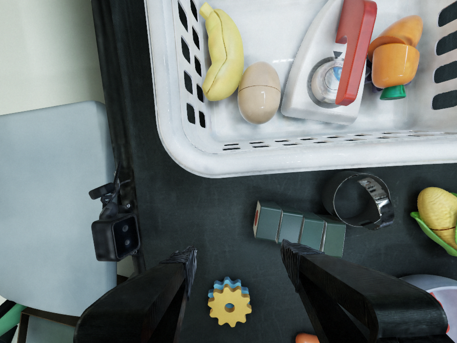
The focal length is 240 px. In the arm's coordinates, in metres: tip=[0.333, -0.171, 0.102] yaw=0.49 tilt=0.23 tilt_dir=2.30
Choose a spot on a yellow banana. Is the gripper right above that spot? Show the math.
Yellow banana: pixel (226, 37)
Spot straight below the gripper: (235, 200)
Offset right in the picture ≈ -0.005 m
Offset up in the picture ≈ 0.163 m
Picture right, in the arm's axes = (cos(yaw), sin(yaw)) = (cos(0.49), sin(0.49)) = (0.882, 0.471)
Picture up, in the arm's axes = (-sin(yaw), cos(yaw)) = (-0.471, 0.882)
Move = offset right * picture right + offset up * picture up = -0.005 * (0.882, 0.471) + 0.163 * (-0.471, 0.882) = (-0.081, 0.141) m
New position = tip + move = (0.333, -0.171) + (-0.081, 0.141) = (0.252, -0.030) m
Distance to move = sqrt((-0.081)^2 + 0.141^2) = 0.163 m
Lined up (within 0.02 m)? 0.163 >= 0.02, so no
